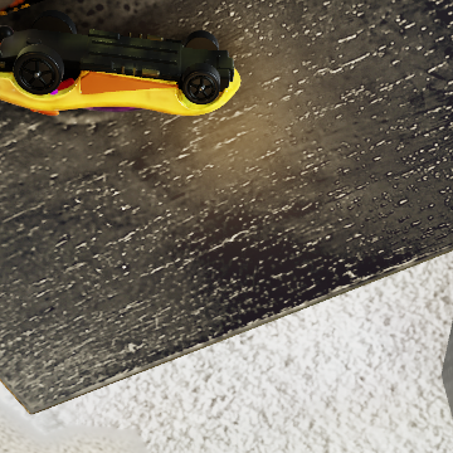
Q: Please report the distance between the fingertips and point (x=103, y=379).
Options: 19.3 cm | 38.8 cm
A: 19.3 cm
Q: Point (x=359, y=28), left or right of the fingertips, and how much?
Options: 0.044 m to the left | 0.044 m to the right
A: 0.044 m to the right
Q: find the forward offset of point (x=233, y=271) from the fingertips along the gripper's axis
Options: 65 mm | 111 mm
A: 111 mm
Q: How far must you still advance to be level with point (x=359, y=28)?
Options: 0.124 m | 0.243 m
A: 0.124 m
